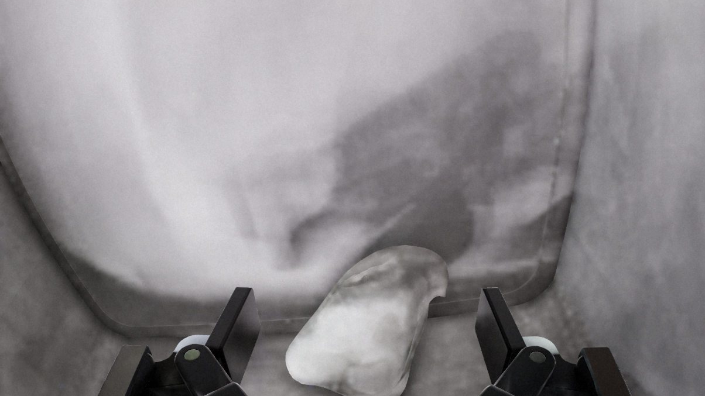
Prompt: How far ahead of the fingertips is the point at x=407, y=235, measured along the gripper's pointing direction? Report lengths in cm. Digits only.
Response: 0.7

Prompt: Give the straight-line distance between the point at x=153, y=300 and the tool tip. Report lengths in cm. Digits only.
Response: 11.6

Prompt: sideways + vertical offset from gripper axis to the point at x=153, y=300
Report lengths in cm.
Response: 11.4 to the left, 1.7 down

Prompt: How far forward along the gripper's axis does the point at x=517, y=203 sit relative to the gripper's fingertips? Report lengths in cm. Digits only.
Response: 0.6

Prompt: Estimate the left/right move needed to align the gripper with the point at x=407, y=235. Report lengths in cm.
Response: 1.7 to the right

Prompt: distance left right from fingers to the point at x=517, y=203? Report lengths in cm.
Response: 6.3 to the right

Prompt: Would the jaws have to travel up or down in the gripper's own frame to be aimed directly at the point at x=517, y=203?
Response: up

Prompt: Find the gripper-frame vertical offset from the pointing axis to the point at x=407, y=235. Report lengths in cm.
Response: 2.2 up

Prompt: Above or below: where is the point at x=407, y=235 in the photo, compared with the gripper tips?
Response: above

